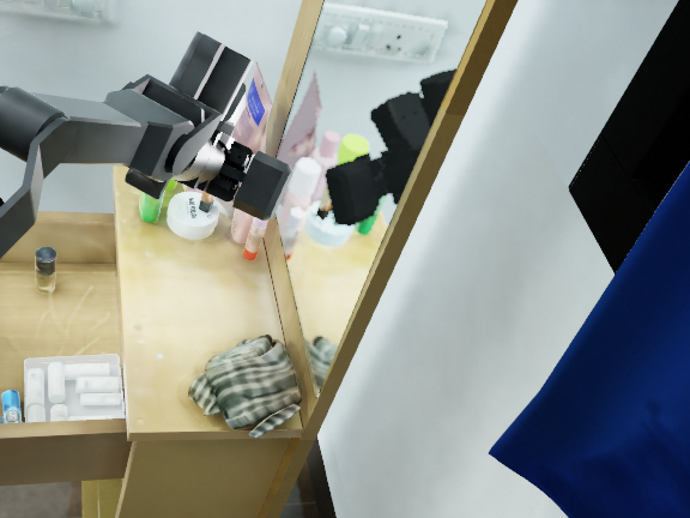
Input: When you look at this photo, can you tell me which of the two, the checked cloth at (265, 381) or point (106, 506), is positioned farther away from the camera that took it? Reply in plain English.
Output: Point (106, 506), it's more distant.
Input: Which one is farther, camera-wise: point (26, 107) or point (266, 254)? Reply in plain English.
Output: I'd go with point (266, 254).
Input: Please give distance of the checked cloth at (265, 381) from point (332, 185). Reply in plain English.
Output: approx 20.7 cm
